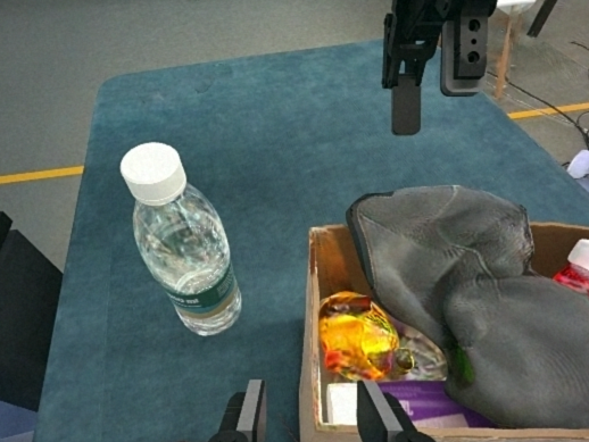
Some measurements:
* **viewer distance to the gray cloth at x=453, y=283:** 24.8 centimeters
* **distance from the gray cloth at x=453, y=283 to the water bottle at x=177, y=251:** 19.4 centimeters
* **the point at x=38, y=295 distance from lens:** 46.5 centimeters
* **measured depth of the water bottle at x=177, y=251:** 22.2 centimeters
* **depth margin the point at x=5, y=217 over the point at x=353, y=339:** 20.3 centimeters
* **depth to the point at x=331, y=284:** 30.6 centimeters
